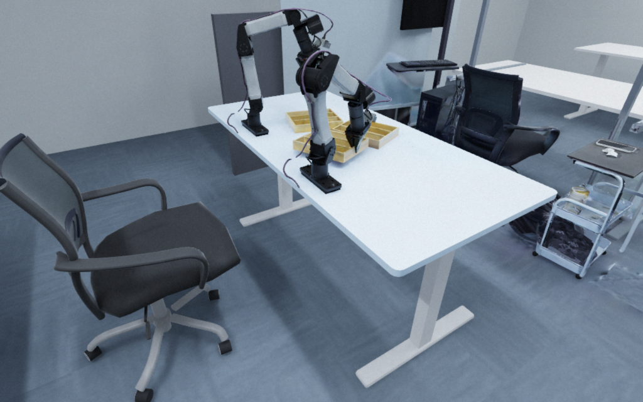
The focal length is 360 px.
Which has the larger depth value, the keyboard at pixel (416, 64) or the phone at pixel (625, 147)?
keyboard
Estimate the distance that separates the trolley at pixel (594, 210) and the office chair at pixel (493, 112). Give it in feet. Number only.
2.6
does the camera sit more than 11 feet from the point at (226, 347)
No
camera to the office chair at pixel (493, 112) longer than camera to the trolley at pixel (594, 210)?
Yes
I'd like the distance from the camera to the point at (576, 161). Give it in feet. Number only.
5.9
